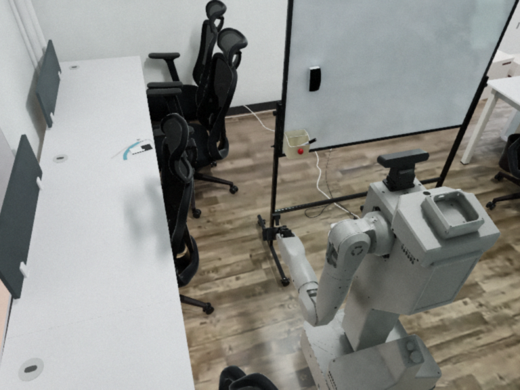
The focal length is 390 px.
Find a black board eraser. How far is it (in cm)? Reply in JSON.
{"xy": [315, 76], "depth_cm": 180.8}
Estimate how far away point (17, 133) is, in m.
2.047
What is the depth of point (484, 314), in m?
2.374
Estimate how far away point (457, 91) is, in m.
2.199
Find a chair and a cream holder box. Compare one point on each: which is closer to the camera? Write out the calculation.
Chair: at (177, 140), depth ≈ 159.3 cm
Cream holder box: at (299, 151), depth ≈ 197.7 cm
Depths: 159.3 < 197.7
Closer: chair
